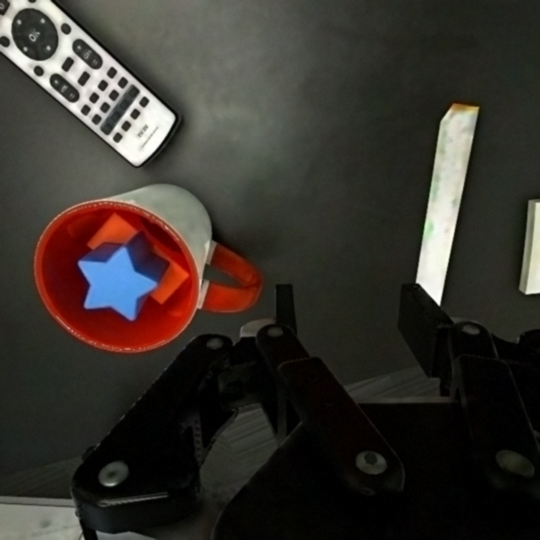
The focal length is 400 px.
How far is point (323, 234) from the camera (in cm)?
32.6
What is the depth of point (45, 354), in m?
0.369
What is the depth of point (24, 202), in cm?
31.8
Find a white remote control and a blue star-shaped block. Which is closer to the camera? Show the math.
White remote control: at (91, 78), depth ~ 26.6 cm
Blue star-shaped block: at (119, 270), depth ~ 21.7 cm
Depths: 21.7 < 26.6
Closer to the camera: blue star-shaped block
